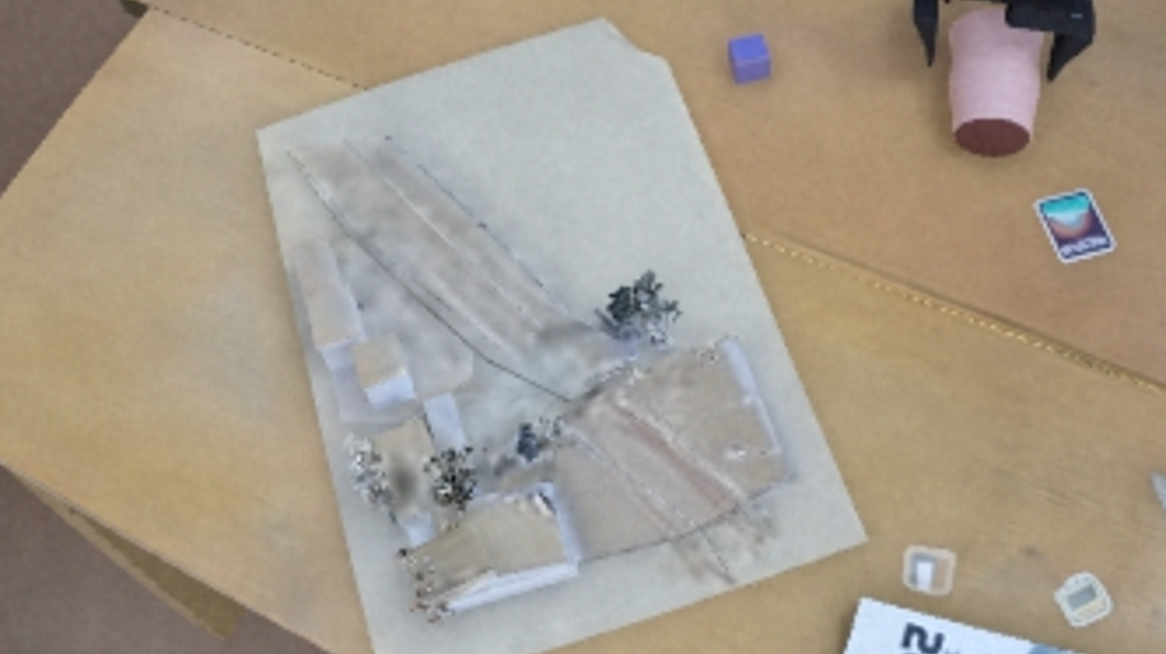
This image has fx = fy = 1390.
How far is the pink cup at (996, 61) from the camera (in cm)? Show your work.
Actual size ≈ 12.3 cm
Edges: (996, 6), (996, 157)
Size in the image = 157 - 6 = 151 px
Distance from the camera = focal length × actual size / size in the image = 1390 × 12.3 / 151 = 113.2 cm
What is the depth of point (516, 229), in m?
1.087
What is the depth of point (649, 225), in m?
1.089
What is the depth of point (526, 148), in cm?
112.7
